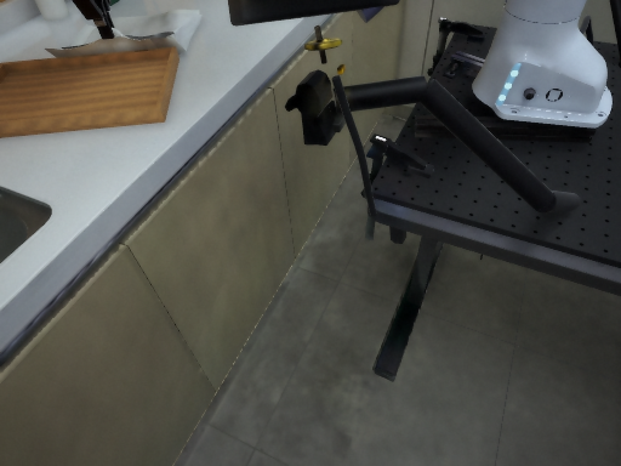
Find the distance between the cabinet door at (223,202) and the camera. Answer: 85.5 centimetres
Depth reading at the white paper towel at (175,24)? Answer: 88.6 centimetres
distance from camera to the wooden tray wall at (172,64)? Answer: 76.5 centimetres
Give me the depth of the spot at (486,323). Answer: 135.4 centimetres
